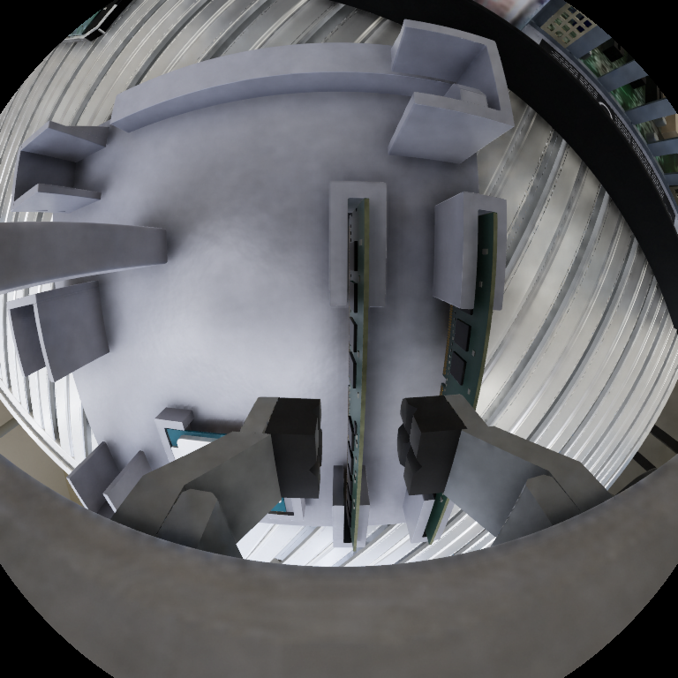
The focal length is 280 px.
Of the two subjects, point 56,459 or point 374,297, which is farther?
point 56,459

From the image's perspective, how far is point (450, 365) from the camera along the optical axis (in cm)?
9.6

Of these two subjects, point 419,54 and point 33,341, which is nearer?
point 419,54

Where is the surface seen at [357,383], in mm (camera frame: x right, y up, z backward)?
(5, -13, -84)

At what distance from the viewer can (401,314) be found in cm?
10.1

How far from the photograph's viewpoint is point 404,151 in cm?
7.9

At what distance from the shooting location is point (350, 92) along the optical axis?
3.00 inches

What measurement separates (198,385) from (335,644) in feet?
0.381

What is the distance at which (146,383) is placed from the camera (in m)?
0.109

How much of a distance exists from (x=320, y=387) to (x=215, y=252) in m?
0.065

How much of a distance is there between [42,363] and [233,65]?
0.502 ft

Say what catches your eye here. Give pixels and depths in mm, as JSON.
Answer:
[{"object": "ram stick", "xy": [359, 261], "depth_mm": 72}]

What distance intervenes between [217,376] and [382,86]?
0.130m

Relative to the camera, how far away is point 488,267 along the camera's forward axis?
0.223 feet

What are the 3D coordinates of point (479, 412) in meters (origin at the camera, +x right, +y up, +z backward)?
(0.067, -0.035, -0.119)

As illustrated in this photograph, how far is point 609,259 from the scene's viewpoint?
3.82 inches

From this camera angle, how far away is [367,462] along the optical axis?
120mm

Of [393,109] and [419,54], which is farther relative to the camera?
[393,109]
